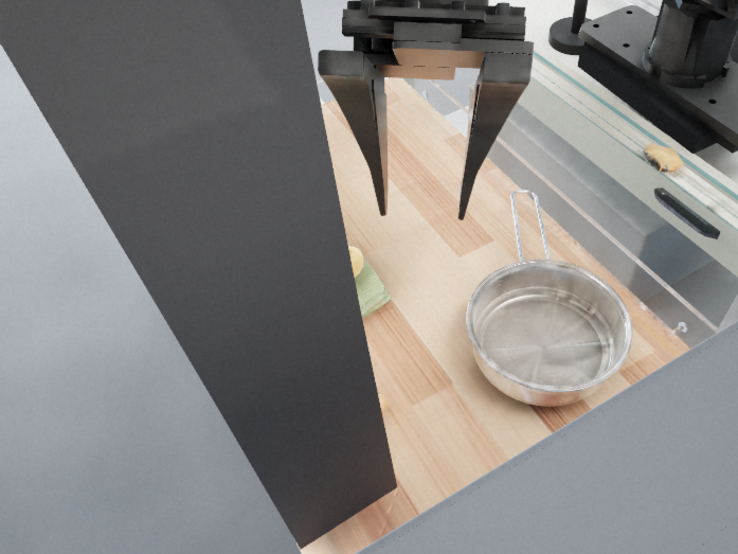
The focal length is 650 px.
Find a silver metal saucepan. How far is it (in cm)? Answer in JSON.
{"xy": [517, 316], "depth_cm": 43.2}
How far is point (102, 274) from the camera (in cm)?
117.7
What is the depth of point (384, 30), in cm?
28.6
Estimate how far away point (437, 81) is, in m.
1.49
